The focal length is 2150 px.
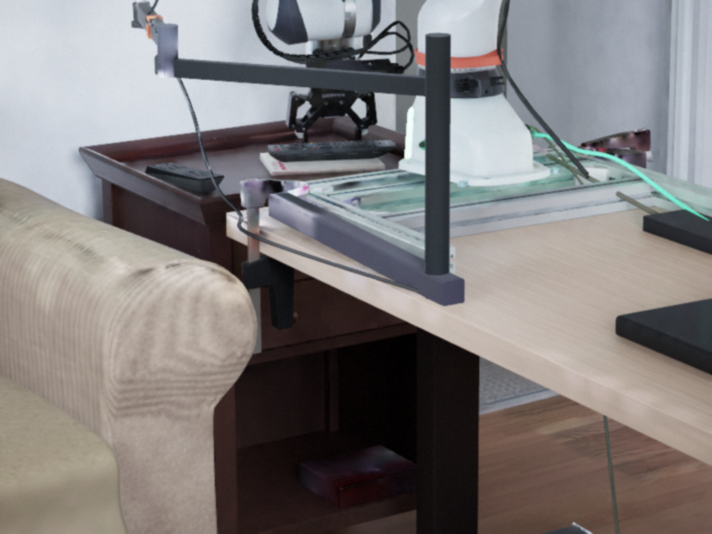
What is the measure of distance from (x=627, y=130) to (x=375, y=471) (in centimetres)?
156.7

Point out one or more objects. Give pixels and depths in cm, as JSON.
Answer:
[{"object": "black remote", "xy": [306, 148], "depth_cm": 351.7}, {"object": "dark grey remote", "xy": [191, 175], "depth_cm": 336.5}, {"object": "white book", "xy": [325, 165], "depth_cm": 350.3}]

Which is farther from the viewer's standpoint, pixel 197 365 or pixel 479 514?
pixel 479 514

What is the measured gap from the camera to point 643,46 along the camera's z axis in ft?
15.695

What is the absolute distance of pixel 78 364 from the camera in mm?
2773

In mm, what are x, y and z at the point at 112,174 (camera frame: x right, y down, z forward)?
(-394, -149, 3480)

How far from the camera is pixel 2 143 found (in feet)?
11.792

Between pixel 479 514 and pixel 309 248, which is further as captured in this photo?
pixel 479 514

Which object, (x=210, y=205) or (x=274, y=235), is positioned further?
(x=210, y=205)

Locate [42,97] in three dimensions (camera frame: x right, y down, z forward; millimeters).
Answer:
(-528, -285, 3616)

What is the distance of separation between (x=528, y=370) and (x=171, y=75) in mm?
605

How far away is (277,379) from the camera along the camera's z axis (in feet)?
12.525

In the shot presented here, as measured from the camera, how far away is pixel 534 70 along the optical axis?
5.168 metres

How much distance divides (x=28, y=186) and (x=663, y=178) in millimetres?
1155

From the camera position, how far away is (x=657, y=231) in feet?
9.438

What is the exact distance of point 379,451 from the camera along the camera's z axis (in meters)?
3.672

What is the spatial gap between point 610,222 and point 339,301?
24.03 inches

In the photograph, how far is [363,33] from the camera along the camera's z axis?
3.437 metres
